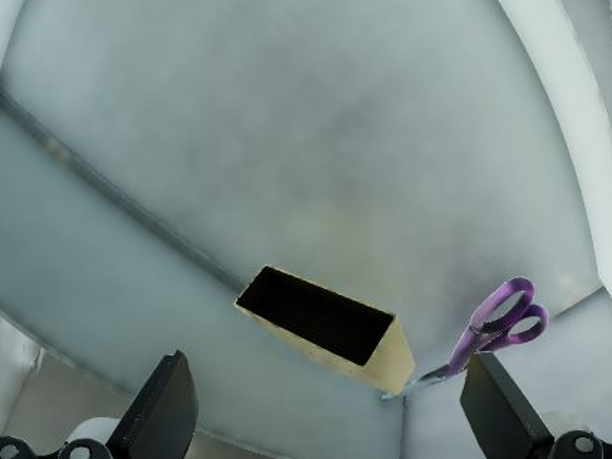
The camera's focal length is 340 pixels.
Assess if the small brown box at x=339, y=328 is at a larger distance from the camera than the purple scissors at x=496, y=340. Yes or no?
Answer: no
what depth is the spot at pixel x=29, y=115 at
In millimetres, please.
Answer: 115
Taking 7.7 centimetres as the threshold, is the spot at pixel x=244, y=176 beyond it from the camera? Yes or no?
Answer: yes
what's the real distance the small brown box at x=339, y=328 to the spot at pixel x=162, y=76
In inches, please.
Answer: 4
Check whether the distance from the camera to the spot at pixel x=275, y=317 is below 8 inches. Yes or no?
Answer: yes
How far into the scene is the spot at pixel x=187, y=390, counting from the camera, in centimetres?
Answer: 8
